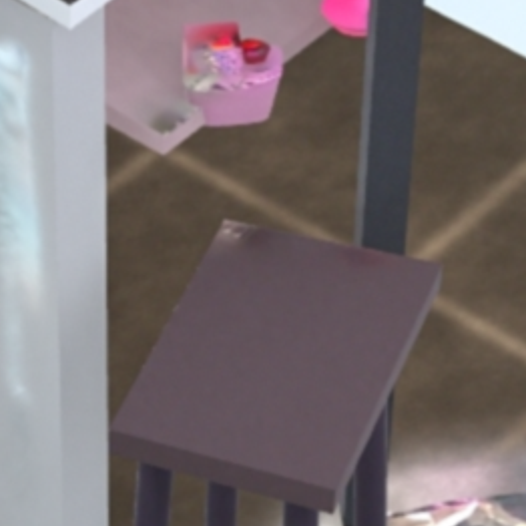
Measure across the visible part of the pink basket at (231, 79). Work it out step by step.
Actual size ~ 9.2 cm
Edges: (232, 22), (232, 123)
Size in the image = 123 - 22 = 101 px
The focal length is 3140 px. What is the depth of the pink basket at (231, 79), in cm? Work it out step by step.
Distance from the camera = focal length * actual size / size in the image = 3140 * 9.2 / 101 = 286.0 cm
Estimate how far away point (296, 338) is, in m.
2.791
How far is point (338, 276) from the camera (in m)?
2.850
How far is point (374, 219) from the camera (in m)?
2.951
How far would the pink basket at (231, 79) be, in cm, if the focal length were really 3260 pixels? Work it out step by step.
Distance from the camera = focal length * actual size / size in the image = 3260 * 9.2 / 101 = 297.0 cm
